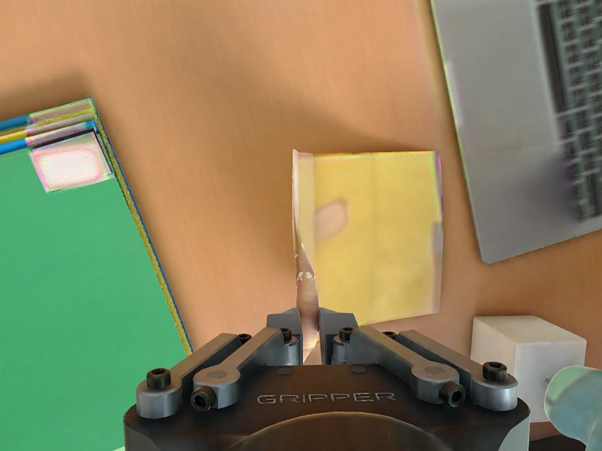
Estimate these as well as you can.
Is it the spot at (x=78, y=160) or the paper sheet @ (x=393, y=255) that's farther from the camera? paper sheet @ (x=393, y=255)
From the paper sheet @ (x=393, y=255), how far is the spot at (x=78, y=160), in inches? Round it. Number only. 10
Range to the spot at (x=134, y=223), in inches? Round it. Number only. 14
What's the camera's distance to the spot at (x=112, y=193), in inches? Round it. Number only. 14
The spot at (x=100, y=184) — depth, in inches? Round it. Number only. 14
